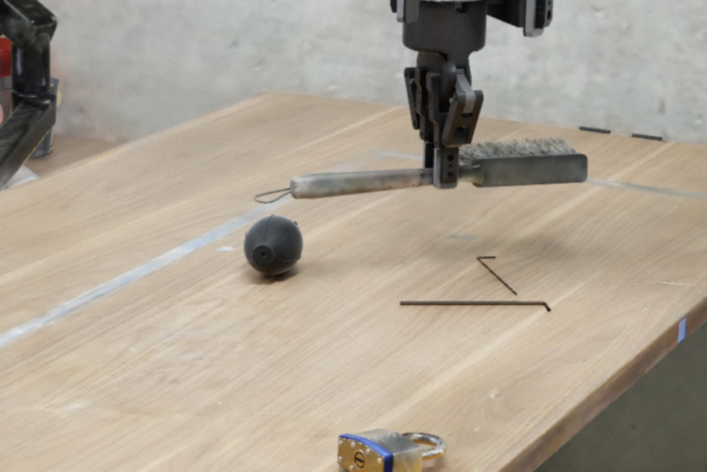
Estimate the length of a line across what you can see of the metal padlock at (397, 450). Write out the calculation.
Real size ≈ 7.8 cm
Edge pixels: (337, 450), (446, 450)
Size in the image = 446 - 337 = 109 px
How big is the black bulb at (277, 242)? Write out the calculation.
Real size ≈ 5.6 cm
Edge pixels: (244, 254), (301, 235)
Size in the image = √((301 - 244)² + (254 - 235)²) = 60 px
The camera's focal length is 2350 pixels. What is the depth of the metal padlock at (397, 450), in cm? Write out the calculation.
Depth = focal length × real size / size in the image = 2350 × 7.8 / 109 = 168.2 cm
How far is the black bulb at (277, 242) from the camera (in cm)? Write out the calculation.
Depth = focal length × real size / size in the image = 2350 × 5.6 / 60 = 219.3 cm
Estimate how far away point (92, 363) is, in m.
1.859
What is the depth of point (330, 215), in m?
2.317
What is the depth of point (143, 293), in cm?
204.5
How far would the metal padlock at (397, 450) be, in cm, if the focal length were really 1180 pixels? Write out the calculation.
Depth = focal length × real size / size in the image = 1180 × 7.8 / 109 = 84.4 cm
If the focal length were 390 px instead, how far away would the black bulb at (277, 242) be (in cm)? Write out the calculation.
Depth = focal length × real size / size in the image = 390 × 5.6 / 60 = 36.4 cm
